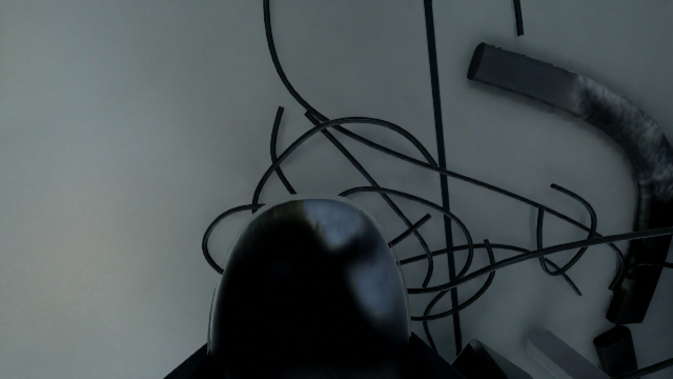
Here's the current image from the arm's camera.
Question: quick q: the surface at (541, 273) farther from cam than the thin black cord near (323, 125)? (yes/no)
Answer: Yes

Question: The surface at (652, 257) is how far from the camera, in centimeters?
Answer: Roughly 18.8 centimeters from the viewpoint.

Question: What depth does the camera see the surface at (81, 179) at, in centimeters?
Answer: It's about 13.5 centimeters away.

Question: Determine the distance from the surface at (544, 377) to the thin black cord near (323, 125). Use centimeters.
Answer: I get 23.1 centimeters.

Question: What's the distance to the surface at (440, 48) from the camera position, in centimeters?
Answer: It's roughly 14.2 centimeters from the lens.

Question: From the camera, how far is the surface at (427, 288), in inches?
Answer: 5.3 inches, roughly.

